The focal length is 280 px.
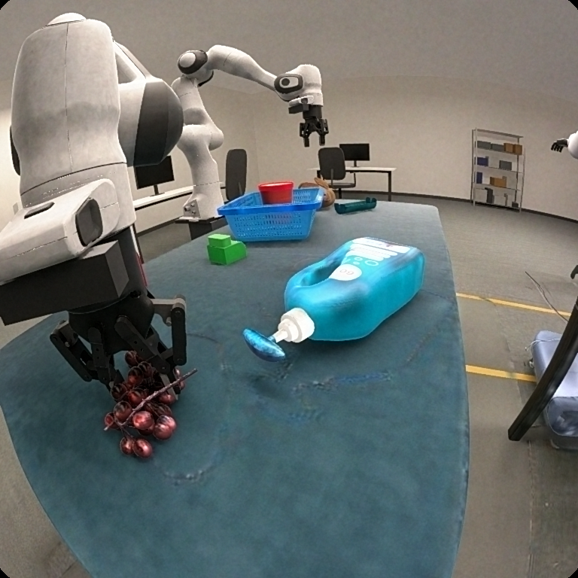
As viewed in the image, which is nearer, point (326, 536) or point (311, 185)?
point (326, 536)

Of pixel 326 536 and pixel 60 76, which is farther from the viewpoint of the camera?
pixel 326 536

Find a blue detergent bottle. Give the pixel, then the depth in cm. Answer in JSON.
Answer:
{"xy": [375, 273], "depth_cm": 30.6}

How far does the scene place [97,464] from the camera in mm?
171

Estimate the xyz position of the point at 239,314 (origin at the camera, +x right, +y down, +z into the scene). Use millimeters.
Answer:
(-71, 36, 395)

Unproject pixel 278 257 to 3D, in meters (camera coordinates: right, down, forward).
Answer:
(-0.024, -0.069, 0.599)

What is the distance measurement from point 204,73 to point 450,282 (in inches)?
44.70

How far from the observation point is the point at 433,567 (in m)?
0.092

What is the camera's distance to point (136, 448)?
0.588 ft

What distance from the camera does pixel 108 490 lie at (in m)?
0.151

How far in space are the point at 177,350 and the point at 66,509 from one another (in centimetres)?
18.5

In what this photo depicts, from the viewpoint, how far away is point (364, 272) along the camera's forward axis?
30.8 cm

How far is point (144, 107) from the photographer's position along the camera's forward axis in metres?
0.196

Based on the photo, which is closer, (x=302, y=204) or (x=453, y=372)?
(x=453, y=372)

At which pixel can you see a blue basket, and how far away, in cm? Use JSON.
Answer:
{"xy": [254, 210], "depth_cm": 63.6}

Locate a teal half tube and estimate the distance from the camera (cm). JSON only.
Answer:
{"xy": [340, 211], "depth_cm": 94.9}

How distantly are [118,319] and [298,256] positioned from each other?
1.451ft

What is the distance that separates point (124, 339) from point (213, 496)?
0.462ft

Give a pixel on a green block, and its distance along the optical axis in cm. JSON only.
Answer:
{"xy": [230, 250], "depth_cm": 58.1}

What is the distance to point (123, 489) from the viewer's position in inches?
6.08

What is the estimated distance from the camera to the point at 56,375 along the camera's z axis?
10.79 inches
